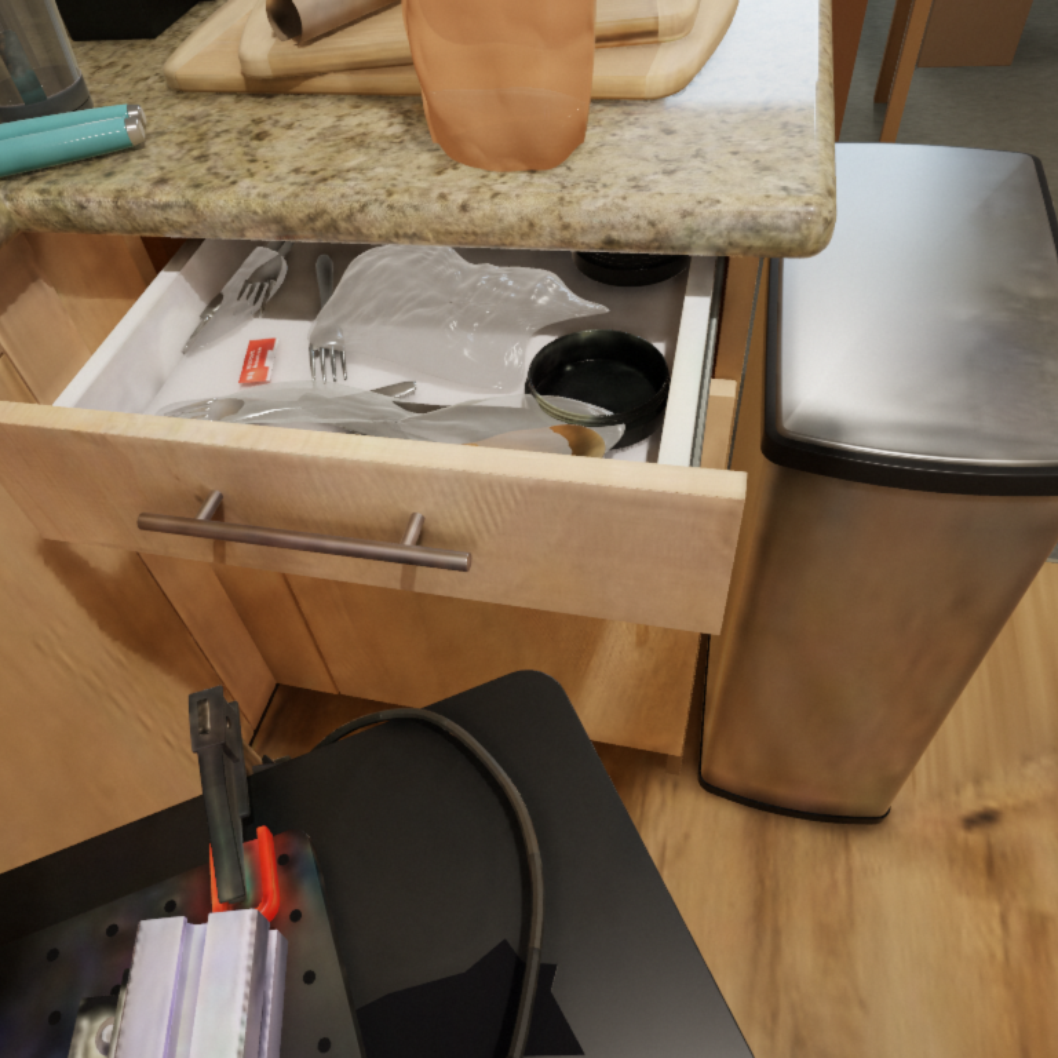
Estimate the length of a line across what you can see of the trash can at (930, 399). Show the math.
Actual size ~ 76.4 cm
Edge pixels: (874, 823), (964, 147)
Apparent size = sqrt((964 - 874)**2 + (823 - 147)**2) = 682 px
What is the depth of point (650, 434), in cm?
54.3
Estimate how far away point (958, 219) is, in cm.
79.4
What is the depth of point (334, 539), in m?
0.463
